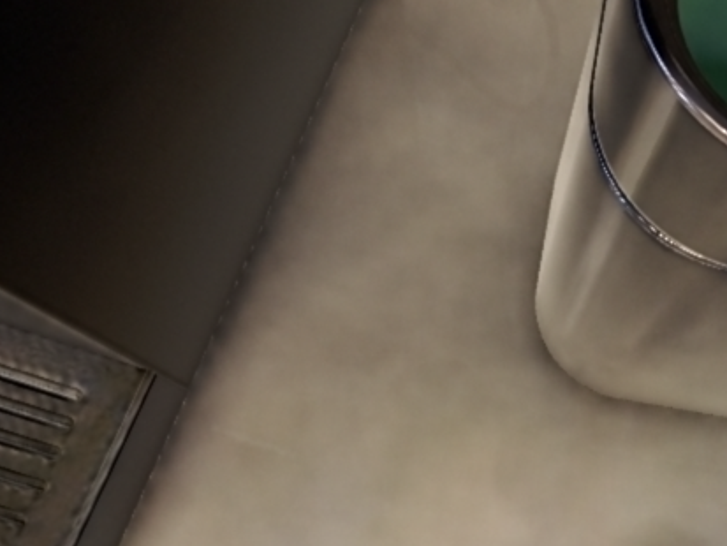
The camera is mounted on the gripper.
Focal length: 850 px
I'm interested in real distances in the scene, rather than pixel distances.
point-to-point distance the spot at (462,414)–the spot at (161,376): 10.9 cm
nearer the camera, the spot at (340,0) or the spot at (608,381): the spot at (608,381)
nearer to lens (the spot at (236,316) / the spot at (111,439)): the spot at (111,439)
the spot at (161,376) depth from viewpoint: 32.3 cm
